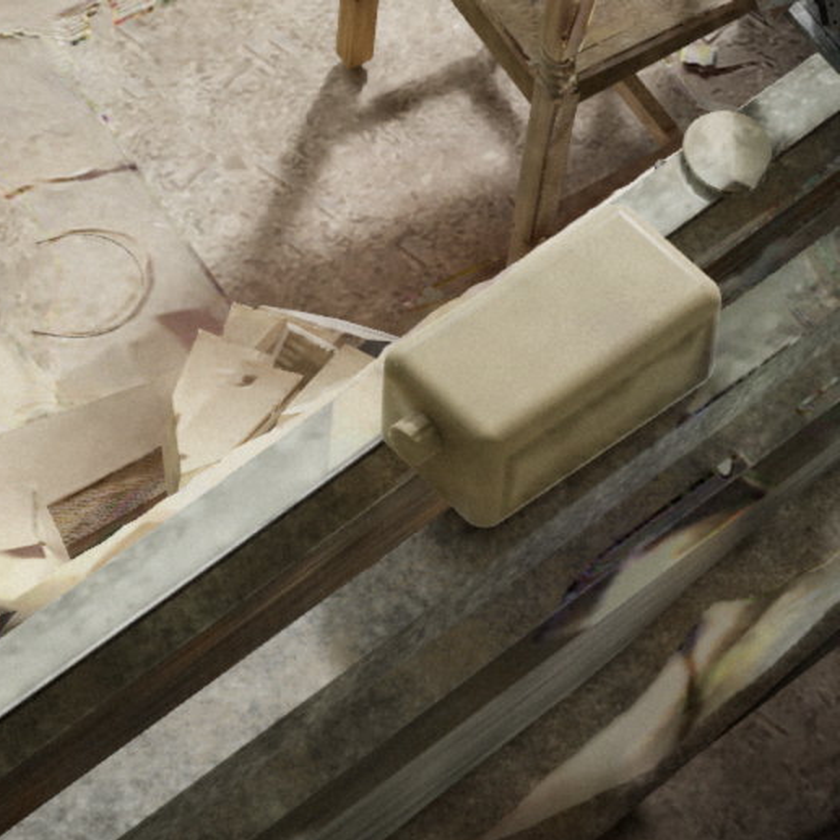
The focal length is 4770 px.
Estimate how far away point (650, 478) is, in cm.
423.5
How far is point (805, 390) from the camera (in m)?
4.293
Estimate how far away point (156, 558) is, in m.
4.107
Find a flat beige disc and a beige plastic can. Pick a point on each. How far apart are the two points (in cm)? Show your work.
Flat beige disc: pixel (725, 156), depth ≈ 432.8 cm
Beige plastic can: pixel (627, 320), depth ≈ 407.7 cm
Gap across the image ≈ 19.1 cm
Depth gap = 432.8 − 407.7 = 25.1 cm
Total distance = √(gap across the image² + depth gap²) = √(19.1² + 25.1²) = 31.5 cm
